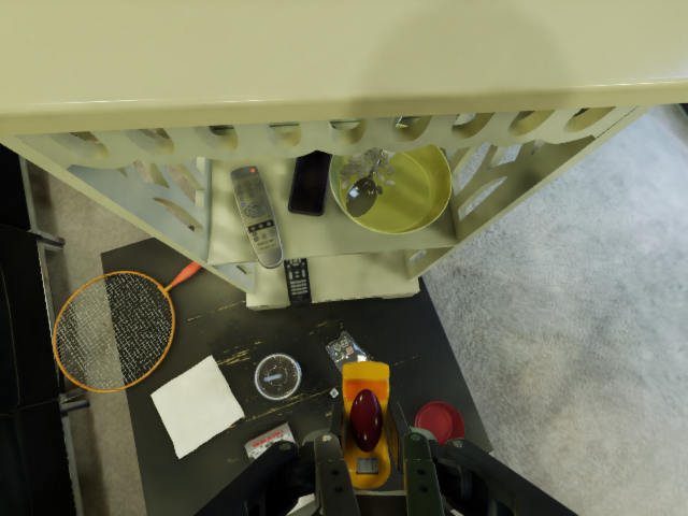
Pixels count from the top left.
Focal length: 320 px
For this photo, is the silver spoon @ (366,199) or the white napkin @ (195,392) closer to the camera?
The silver spoon, I think.
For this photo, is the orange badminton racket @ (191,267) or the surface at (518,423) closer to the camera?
The orange badminton racket @ (191,267), I think.
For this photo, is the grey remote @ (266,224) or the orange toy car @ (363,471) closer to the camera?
The orange toy car, I think.
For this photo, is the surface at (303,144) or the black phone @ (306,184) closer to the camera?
The surface at (303,144), I think.
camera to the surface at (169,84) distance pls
Roughly 5.4in from the viewpoint.
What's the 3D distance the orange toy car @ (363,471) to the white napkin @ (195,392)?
About 29.0in, straight-line.
